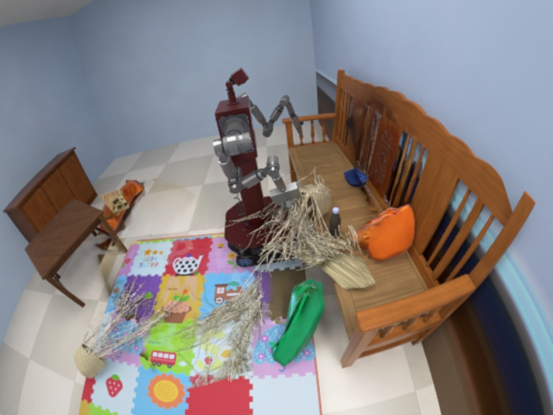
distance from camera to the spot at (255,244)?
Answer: about 1.56 meters
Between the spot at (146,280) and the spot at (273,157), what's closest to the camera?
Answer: the spot at (273,157)
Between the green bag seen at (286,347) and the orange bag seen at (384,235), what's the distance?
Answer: about 0.81 meters
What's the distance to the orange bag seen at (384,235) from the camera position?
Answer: about 1.14 meters
